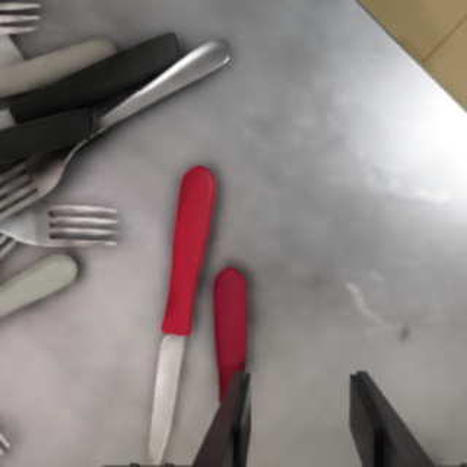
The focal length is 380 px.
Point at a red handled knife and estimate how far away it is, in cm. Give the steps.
Position in the image: (229, 296)
Endpoints: (214, 335), (247, 335)
Apparent size = 247 − 214 = 33 px
Actual size ≈ 1.9 cm
Distance = focal length × actual size ÷ apparent size = 380 × 1.9 ÷ 33 = 21.9 cm
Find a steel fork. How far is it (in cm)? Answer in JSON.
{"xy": [54, 159], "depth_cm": 21.2}
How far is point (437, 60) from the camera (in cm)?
106.1
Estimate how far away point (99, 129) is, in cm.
20.7
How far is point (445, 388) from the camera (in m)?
0.231
